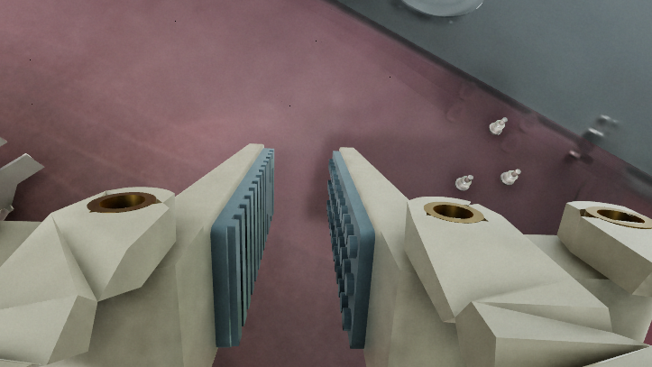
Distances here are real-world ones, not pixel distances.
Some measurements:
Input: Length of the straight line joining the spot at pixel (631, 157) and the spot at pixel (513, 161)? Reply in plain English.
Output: About 62 millimeters apart.
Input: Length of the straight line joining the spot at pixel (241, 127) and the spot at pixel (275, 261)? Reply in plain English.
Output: About 61 millimeters apart.
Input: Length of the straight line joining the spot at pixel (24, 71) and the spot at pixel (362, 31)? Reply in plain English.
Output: About 160 millimeters apart.
